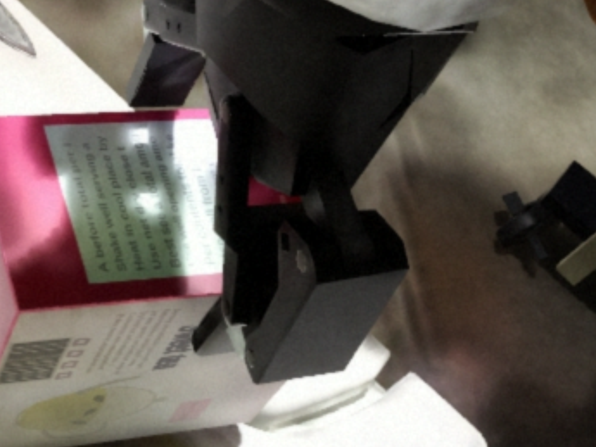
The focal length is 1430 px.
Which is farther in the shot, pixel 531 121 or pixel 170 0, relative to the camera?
pixel 531 121

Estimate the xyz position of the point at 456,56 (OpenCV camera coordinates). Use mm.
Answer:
(219, -231, 1992)

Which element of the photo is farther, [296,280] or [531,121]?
[531,121]

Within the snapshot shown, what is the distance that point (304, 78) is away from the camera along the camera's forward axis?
0.34 meters

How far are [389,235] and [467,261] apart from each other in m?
1.49

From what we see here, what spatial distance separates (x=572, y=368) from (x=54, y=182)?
145.5cm

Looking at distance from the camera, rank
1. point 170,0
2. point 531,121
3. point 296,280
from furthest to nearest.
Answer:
point 531,121, point 170,0, point 296,280

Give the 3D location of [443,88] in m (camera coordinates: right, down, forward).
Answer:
(0.196, -0.183, 1.955)

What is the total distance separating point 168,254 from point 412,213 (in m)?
1.41

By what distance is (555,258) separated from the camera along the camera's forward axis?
1893 mm

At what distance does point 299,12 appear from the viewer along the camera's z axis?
1.040 ft

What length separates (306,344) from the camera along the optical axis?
376 millimetres

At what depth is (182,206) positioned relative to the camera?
1.495 ft

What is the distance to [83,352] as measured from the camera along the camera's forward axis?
463 millimetres

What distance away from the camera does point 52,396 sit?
49.4 centimetres

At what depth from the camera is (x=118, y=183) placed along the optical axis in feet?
1.48

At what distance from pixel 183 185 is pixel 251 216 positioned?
0.07 m

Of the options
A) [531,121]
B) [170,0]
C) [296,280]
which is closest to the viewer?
[296,280]

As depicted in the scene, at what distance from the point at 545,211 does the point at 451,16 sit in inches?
59.84

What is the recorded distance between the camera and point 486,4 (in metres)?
0.30

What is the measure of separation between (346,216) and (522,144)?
1.63 metres

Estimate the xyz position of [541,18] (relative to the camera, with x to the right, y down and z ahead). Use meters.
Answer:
(0.351, -0.296, 2.087)
